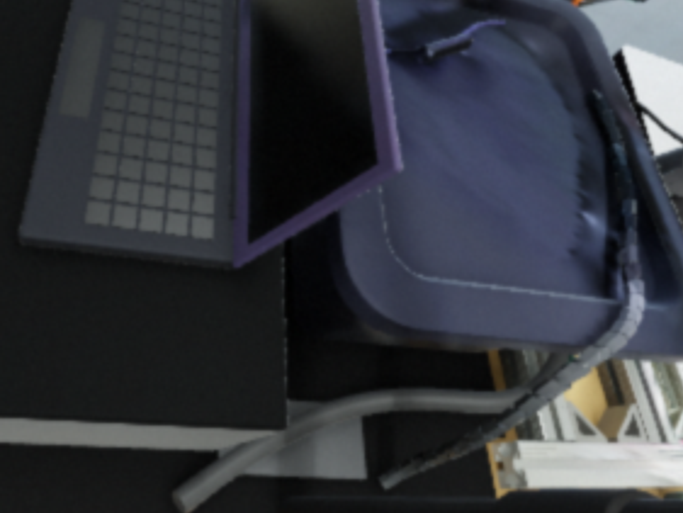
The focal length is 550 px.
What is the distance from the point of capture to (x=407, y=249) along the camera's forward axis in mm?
402

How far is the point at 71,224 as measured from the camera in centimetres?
30.5

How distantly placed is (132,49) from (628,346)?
1.341 feet

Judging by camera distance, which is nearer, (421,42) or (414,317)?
(414,317)

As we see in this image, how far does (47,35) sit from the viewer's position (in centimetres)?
35.7

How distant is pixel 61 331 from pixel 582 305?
35.0 cm

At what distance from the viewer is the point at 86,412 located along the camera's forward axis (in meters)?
0.290

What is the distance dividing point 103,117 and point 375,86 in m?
0.185

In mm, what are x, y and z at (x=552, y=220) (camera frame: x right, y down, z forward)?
(161, -33, 478)

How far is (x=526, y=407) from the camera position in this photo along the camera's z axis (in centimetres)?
41.1

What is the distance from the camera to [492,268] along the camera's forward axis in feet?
1.408

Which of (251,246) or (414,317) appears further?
(414,317)

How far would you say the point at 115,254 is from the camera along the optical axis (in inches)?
12.64

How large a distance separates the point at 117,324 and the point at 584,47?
1.710 ft

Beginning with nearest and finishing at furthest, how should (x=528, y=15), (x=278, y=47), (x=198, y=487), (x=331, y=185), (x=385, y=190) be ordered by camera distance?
1. (x=331, y=185)
2. (x=278, y=47)
3. (x=385, y=190)
4. (x=198, y=487)
5. (x=528, y=15)

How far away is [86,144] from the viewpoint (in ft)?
1.072

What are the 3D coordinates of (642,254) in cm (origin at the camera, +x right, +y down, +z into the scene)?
(23.6, -0.7, 50.6)
